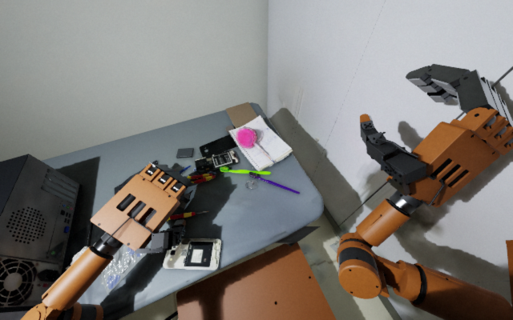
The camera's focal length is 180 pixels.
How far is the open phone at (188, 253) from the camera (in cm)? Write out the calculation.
Actual size ≈ 14.6 cm
Edge pixels: (165, 253), (220, 254)
Apparent size = √((220 − 165)² + (254 − 253)²) = 55 px
Distance from the camera = focal length × actual size / apparent size = 180 × 14.6 / 55 = 47.8 cm
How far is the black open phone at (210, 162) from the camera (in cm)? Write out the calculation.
Actual size ≈ 15.2 cm
Edge pixels: (195, 167), (237, 156)
Apparent size = √((237 − 195)² + (167 − 156)²) = 43 px
Distance from the camera = focal length × actual size / apparent size = 180 × 15.2 / 43 = 63.6 cm
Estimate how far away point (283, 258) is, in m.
0.822
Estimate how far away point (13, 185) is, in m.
0.414
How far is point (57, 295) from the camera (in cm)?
30.0
